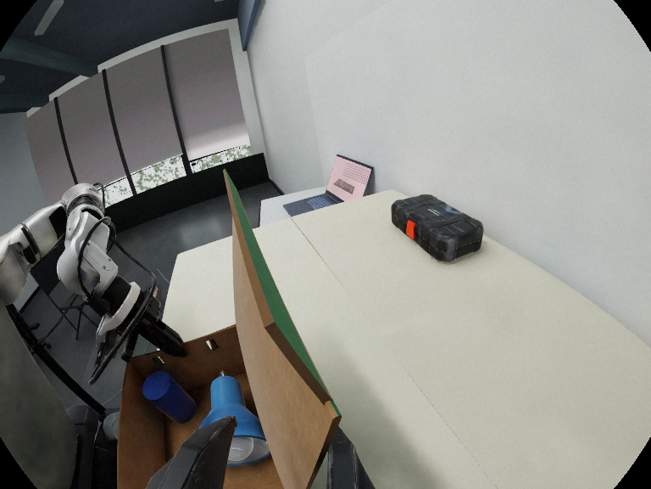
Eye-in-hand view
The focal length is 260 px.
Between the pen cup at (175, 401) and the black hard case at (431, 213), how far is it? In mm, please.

645mm

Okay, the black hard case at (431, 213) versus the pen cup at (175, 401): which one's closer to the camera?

the pen cup

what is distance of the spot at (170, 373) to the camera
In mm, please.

310mm

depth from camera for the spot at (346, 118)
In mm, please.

1188mm

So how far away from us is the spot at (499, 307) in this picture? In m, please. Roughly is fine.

0.39m

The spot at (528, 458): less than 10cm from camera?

no

